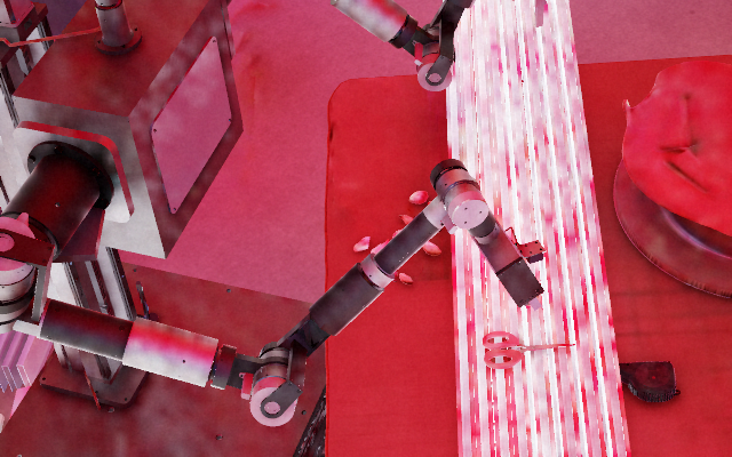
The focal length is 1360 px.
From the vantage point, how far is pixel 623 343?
207.4cm

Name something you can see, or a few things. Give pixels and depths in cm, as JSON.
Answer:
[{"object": "tape measure", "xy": [652, 379], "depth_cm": 197.9}, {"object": "striped slab", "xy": [503, 152], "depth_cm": 233.8}, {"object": "red handled scissors", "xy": [494, 351], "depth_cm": 200.7}]

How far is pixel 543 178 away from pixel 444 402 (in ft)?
1.554

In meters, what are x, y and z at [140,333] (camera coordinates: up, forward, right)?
(-0.138, 1.803, -0.298)

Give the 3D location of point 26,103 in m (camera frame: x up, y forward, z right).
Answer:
(0.172, 1.879, -0.467)

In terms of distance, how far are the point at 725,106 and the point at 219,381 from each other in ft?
3.201

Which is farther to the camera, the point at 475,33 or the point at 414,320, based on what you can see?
the point at 475,33

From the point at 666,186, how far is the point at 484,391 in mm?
455

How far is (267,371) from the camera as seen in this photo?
181.4cm

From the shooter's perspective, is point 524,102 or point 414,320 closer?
point 414,320

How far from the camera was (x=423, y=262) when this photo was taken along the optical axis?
2.224 meters

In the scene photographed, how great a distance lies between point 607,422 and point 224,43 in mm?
801

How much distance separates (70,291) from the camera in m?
2.324

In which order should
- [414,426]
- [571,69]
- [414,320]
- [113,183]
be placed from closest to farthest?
[113,183], [414,426], [414,320], [571,69]

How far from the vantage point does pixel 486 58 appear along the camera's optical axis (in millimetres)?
2499

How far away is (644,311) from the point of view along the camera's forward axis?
83.25 inches

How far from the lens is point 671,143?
2.202 metres

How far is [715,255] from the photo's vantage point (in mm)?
2159
